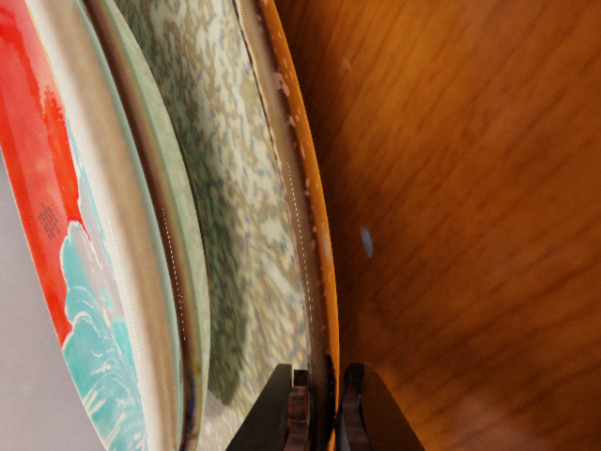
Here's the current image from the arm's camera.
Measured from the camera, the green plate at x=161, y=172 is 4 inches away.
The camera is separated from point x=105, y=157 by 4 inches.
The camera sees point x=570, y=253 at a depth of 3 inches.
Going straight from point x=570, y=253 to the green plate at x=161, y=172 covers 3 inches.
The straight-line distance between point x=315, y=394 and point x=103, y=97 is 3 inches.
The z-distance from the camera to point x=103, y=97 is 4 inches.
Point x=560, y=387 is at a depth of 3 inches.
